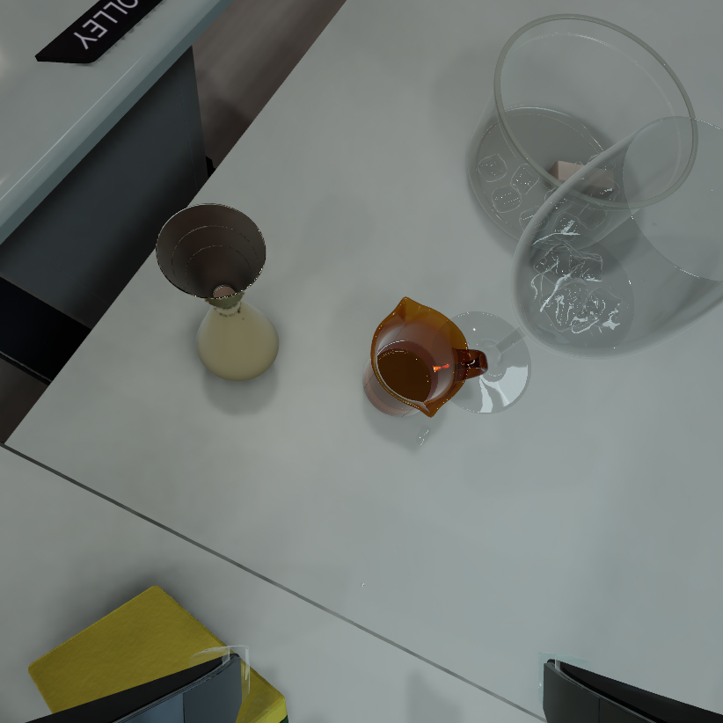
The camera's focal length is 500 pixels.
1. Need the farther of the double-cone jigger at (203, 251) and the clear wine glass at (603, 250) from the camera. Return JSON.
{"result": "double-cone jigger"}
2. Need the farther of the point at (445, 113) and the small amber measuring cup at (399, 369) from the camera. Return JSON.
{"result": "point at (445, 113)"}
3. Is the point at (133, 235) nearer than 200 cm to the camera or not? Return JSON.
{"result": true}
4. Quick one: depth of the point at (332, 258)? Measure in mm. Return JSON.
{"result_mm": 364}
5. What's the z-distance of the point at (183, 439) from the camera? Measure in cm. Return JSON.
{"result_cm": 31.5}
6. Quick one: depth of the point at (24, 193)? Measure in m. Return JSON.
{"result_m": 0.359}
